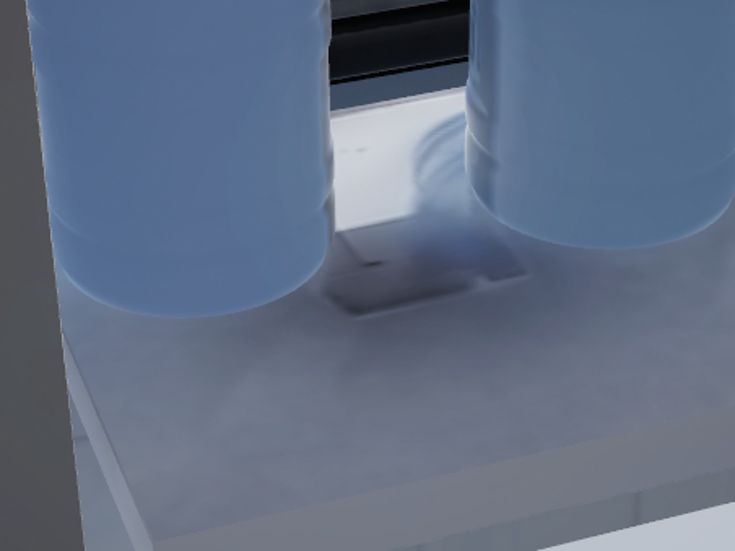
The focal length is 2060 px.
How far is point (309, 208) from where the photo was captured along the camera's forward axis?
6.043 feet

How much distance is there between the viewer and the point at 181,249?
179.3cm

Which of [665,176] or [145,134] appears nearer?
[145,134]

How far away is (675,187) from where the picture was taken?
1905 mm

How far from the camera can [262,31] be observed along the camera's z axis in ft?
5.615

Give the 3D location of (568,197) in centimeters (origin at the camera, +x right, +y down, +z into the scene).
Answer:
(18.6, -7.2, 190.2)

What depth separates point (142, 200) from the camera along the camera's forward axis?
1.774 m

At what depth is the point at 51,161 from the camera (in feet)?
6.010

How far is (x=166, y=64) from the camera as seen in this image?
1.703 metres

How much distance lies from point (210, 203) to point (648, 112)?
40.4 centimetres

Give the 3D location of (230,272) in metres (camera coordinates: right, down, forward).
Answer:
(-0.121, -0.003, 1.813)

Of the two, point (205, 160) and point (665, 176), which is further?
point (665, 176)

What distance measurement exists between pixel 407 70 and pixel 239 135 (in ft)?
2.251

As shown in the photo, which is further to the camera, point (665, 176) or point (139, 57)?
point (665, 176)

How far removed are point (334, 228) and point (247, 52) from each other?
0.832ft

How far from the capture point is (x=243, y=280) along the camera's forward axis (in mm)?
1823

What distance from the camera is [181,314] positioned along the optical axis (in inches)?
72.23

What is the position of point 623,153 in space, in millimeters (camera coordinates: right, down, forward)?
(233, -111, 1869)

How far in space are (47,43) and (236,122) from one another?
17.6 centimetres

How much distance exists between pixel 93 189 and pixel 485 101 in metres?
0.386

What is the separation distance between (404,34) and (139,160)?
617 millimetres
